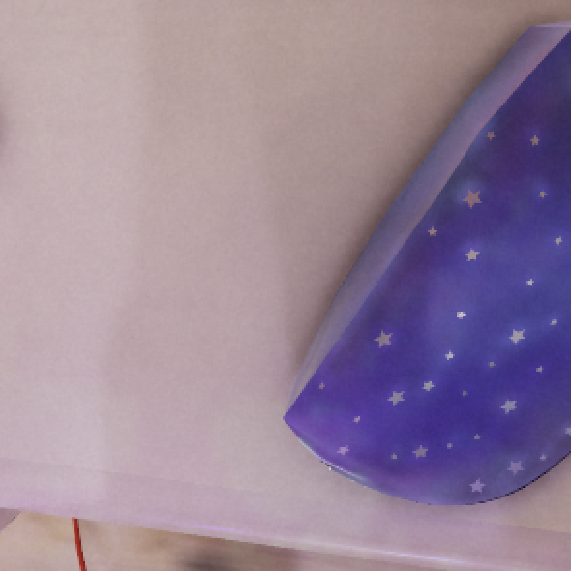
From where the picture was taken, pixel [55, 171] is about 39.6 centimeters away.
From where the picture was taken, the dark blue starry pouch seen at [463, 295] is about 32.4 centimeters away.
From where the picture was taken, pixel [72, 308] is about 40.4 centimeters away.
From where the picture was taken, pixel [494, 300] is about 32.8 centimeters away.
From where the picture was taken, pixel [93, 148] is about 39.2 centimeters away.
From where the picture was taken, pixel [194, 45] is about 37.8 centimeters away.
